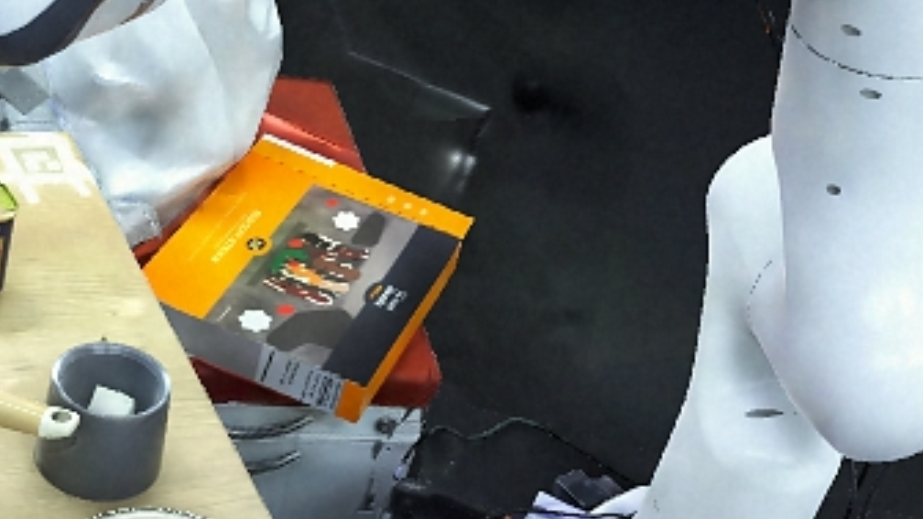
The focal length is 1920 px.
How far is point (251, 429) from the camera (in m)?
1.924
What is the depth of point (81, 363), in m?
1.424
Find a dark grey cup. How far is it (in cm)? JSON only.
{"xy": [75, 465], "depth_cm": 139.3}
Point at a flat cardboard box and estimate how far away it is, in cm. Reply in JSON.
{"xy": [295, 306], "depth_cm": 189.2}
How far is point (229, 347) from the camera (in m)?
1.843
